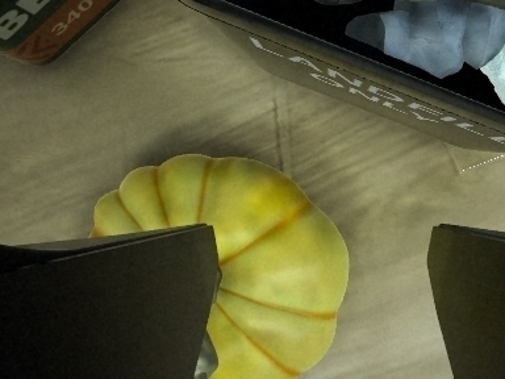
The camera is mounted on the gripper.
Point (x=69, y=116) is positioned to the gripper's left.
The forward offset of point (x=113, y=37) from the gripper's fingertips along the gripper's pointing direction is 20.5 cm.
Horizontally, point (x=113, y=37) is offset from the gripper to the left.
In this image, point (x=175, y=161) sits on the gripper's left.
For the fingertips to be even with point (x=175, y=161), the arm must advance 12.1 cm.
